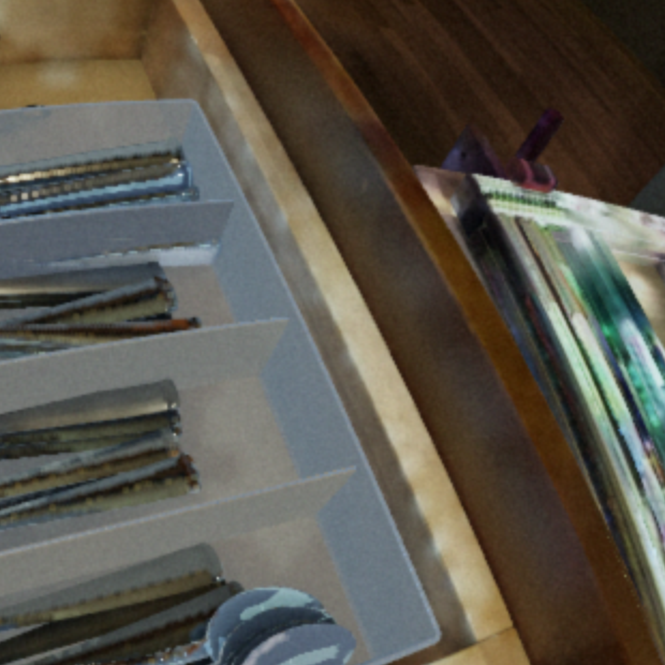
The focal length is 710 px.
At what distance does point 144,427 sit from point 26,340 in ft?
0.198

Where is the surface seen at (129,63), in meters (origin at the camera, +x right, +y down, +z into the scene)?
(-0.130, -0.185, 0.441)

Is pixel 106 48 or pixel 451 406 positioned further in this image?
pixel 106 48

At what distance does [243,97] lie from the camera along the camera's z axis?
344 millimetres

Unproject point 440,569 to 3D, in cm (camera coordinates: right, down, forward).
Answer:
(3.8, 8.0, 23.1)

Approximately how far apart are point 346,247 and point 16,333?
139 millimetres

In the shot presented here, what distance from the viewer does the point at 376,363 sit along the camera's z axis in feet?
0.883

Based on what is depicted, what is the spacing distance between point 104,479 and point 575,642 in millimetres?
181

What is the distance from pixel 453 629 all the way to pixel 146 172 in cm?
25.7

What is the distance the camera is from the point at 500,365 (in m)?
0.229

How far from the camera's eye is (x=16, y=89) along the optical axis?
0.391 metres

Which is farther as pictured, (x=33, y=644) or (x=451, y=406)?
(x=451, y=406)

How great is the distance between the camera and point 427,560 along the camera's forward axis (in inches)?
9.32

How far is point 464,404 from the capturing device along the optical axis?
0.795 feet

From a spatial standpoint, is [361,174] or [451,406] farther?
[361,174]

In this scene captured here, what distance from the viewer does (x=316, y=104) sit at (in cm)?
30.3

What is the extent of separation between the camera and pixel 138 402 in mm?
278
